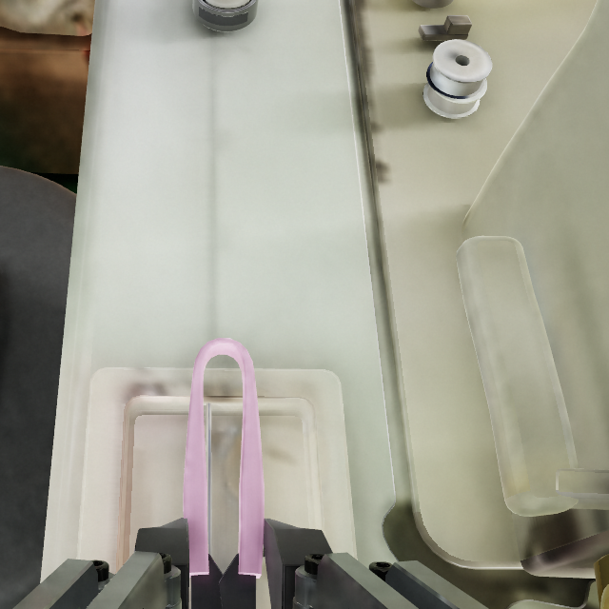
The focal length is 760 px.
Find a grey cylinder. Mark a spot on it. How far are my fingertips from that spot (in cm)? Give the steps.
Where the fingertips would meet: pixel (222, 527), depth ≈ 22.6 cm
Grey cylinder: pixel (210, 14), depth ≈ 35.3 cm
Ahead = object depth - fingertip depth = 35.3 - 22.6 = 12.7 cm
Right of the fingertips ≈ -0.4 cm
Down from the fingertips ≈ -20.0 cm
Total distance = √(ahead² + right² + down²) = √(12.7² + (-0.4)² + (-20.0)²) = 23.7 cm
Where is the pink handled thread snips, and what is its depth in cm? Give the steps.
Position in the image: (195, 496)
Edges: (184, 473), (263, 473)
Span in pixels = 263 - 184 = 79 px
Real span ≈ 2.4 cm
Depth = focal length × real span / span in pixels = 760 × 2.4 / 79 = 23.1 cm
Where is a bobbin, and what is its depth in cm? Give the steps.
Position in the image: (458, 67)
Edges: (445, 96), (471, 42)
Span in pixels = √((471 - 445)² + (96 - 42)²) = 60 px
Real span ≈ 2.7 cm
Depth = focal length × real span / span in pixels = 760 × 2.7 / 60 = 34.2 cm
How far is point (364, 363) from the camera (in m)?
0.283
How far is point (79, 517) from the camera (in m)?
0.253
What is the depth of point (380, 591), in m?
0.131
